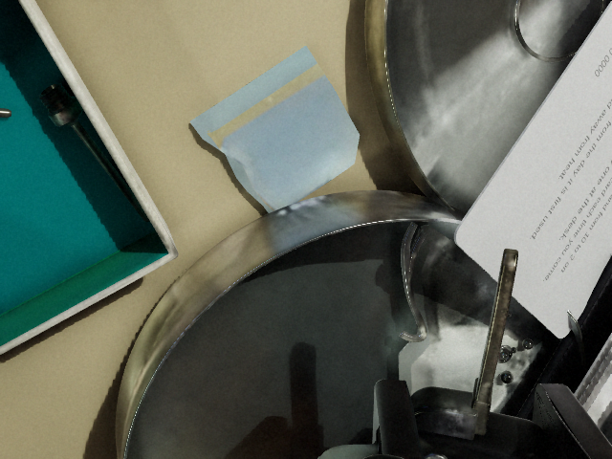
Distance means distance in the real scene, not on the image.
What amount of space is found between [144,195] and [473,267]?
9.3 centimetres

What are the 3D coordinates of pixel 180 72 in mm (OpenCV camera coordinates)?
(-29, -36, 166)

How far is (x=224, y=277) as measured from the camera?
0.539ft

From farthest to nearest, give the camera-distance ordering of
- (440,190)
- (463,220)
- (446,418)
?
(440,190)
(463,220)
(446,418)

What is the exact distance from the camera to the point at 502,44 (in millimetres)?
187

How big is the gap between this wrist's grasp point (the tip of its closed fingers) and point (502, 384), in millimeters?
48

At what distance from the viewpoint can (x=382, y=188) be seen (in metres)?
0.193

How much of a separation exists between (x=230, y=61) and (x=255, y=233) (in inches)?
1.59

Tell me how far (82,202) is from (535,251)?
11.2 centimetres

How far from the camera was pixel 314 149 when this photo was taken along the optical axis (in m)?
0.181

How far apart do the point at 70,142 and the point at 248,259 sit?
0.047 m

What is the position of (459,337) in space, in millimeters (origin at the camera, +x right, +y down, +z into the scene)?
(43, 30, 203)

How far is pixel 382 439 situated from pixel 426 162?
8.1 centimetres

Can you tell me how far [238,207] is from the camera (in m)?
0.182

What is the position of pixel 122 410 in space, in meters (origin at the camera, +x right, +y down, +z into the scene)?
(-0.044, 0.044, 0.176)

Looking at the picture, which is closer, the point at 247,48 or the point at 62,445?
the point at 247,48

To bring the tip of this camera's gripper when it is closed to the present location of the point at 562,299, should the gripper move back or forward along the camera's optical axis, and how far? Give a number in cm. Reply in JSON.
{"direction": "forward", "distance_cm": 2.9}

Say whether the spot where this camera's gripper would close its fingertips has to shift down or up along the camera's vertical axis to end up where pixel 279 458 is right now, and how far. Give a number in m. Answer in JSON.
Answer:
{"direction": "down", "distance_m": 0.023}

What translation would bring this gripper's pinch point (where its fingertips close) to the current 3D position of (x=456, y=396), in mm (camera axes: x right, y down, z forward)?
(-5, -8, -13)

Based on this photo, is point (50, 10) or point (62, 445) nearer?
point (50, 10)

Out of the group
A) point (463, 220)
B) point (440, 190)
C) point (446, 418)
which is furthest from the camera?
point (440, 190)

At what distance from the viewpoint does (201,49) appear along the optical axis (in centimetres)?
16.6

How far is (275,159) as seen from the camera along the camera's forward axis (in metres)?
0.179

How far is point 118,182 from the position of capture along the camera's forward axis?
0.542ft

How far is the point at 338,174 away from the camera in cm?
18.6

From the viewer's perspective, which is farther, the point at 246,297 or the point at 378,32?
the point at 246,297

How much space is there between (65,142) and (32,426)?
0.076 metres
